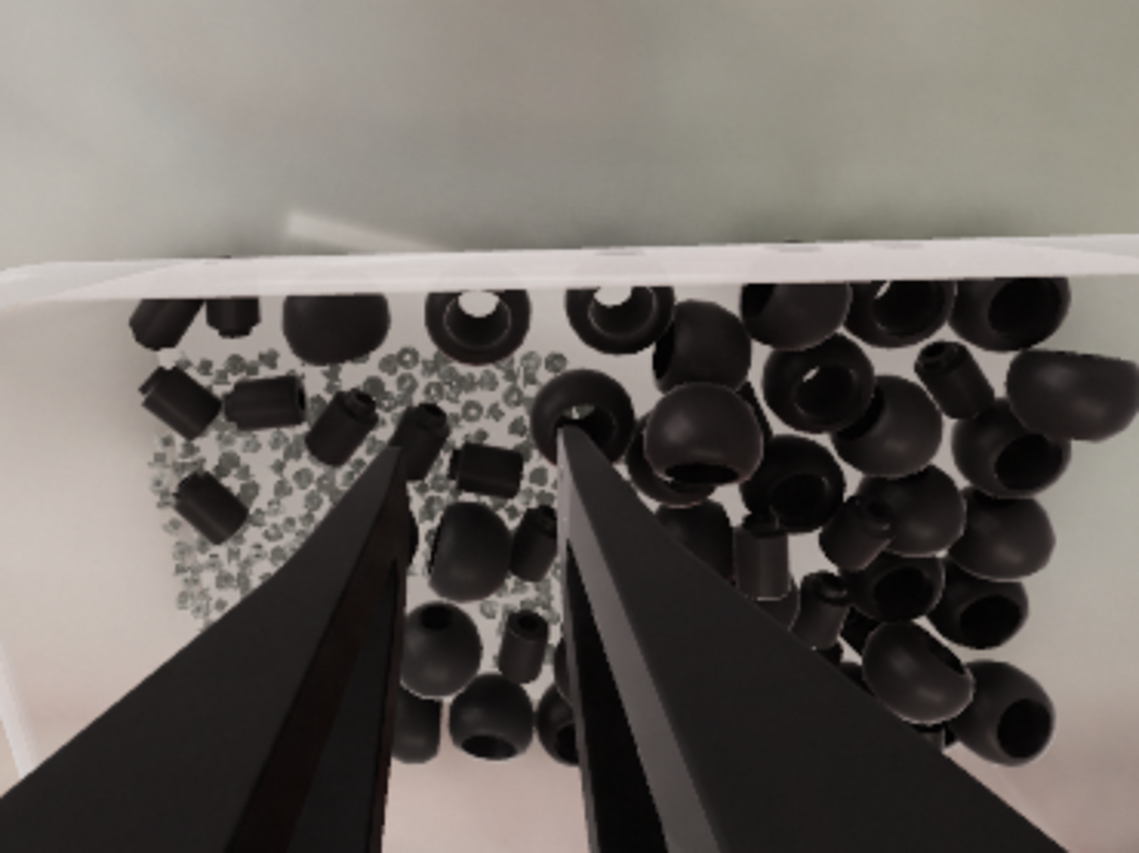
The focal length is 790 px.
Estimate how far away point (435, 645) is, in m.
0.144
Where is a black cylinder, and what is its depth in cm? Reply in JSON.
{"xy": [426, 429], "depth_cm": 13.3}
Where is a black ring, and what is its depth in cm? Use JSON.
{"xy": [460, 334], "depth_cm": 13.3}
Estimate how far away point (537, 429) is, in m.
0.129
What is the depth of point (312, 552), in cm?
7.8
